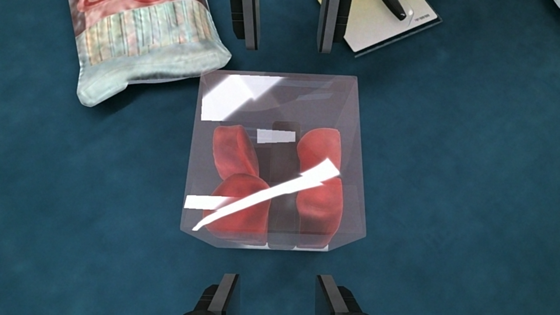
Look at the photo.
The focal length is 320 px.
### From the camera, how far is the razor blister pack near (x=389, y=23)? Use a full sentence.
The photo places the razor blister pack near (x=389, y=23) at a depth of 30.3 centimeters.

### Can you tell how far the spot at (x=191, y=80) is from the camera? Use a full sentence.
Measured from the camera, the spot at (x=191, y=80) is 28.2 centimeters away.

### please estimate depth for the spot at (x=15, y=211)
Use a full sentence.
The camera is separated from the spot at (x=15, y=211) by 24.0 centimeters.

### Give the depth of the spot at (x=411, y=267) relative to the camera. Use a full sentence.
Relative to the camera, the spot at (x=411, y=267) sits at a depth of 23.4 centimeters.

